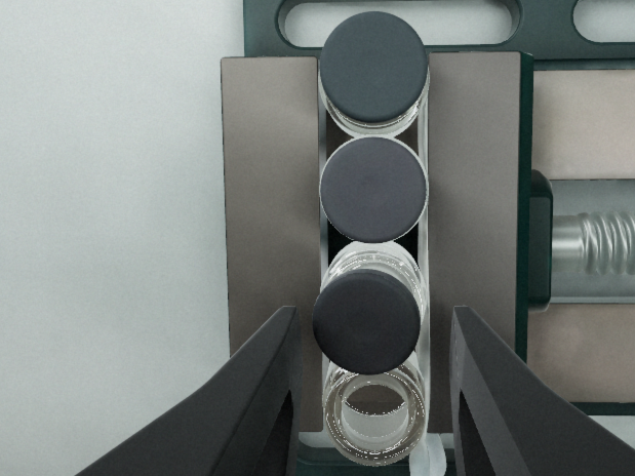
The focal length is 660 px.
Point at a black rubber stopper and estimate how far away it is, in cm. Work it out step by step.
Location: (385, 314)
Endpoints: (328, 283), (405, 360)
Span in pixels = sqrt((405 - 328)^2 + (360 - 283)^2) = 109 px
True span: about 1.9 cm
Distance = focal length * true span / span in pixels = 660 * 1.9 / 109 = 11.5 cm
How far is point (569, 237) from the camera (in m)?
0.14
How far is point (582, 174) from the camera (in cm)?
14.8
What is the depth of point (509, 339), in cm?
13.4
